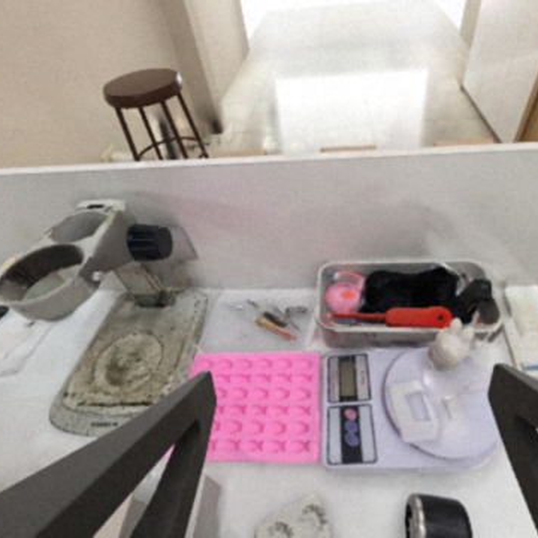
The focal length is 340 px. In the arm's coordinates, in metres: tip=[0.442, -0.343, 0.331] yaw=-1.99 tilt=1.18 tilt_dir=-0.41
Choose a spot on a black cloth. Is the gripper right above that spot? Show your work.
Black cloth: at (410, 286)
Spot straight below the gripper: (350, 524)
Error right in the picture ≈ 0.103 m
Error up in the picture ≈ 0.277 m
Picture right, in the arm's axes = (cos(yaw), sin(yaw)) = (cos(-1.99), sin(-1.99)) = (-0.407, -0.913)
Picture up, in the arm's axes = (-sin(yaw), cos(yaw)) = (0.913, -0.407)
Move = error right × picture right + error up × picture up = 0.103 × (-0.407, -0.913) + 0.277 × (0.913, -0.407) = (0.211, -0.207) m
Goal = tip + move = (0.442, -0.343) + (0.211, -0.207) = (0.653, -0.550) m
Distance to move = √(0.211² + (-0.207)²) = 0.296 m
Lined up (within 0.02 m)? 0.296 ≥ 0.02, so no
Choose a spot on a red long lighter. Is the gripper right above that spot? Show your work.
Red long lighter: at (423, 319)
Spot straight below the gripper: (350, 524)
Error right in the picture ≈ 0.112 m
Error up in the picture ≈ 0.221 m
Picture right, in the arm's axes = (cos(yaw), sin(yaw)) = (cos(-1.99), sin(-1.99)) = (-0.407, -0.913)
Picture up, in the arm's axes = (-sin(yaw), cos(yaw)) = (0.913, -0.407)
Move = error right × picture right + error up × picture up = 0.112 × (-0.407, -0.913) + 0.221 × (0.913, -0.407) = (0.156, -0.192) m
Goal = tip + move = (0.442, -0.343) + (0.156, -0.192) = (0.598, -0.535) m
Distance to move = √(0.156² + (-0.192)²) = 0.247 m
Lined up (within 0.02 m)? 0.247 ≥ 0.02, so no
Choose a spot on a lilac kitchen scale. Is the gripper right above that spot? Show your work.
Lilac kitchen scale: at (350, 381)
Spot straight below the gripper: (350, 524)
Error right in the picture ≈ 0.009 m
Error up in the picture ≈ 0.153 m
Picture right, in the arm's axes = (cos(yaw), sin(yaw)) = (cos(-1.99), sin(-1.99)) = (-0.407, -0.913)
Picture up, in the arm's axes = (-sin(yaw), cos(yaw)) = (0.913, -0.407)
Move = error right × picture right + error up × picture up = 0.009 × (-0.407, -0.913) + 0.153 × (0.913, -0.407) = (0.136, -0.070) m
Goal = tip + move = (0.442, -0.343) + (0.136, -0.070) = (0.578, -0.413) m
Distance to move = √(0.136² + (-0.070)²) = 0.153 m
Lined up (within 0.02 m)? 0.153 ≥ 0.02, so no
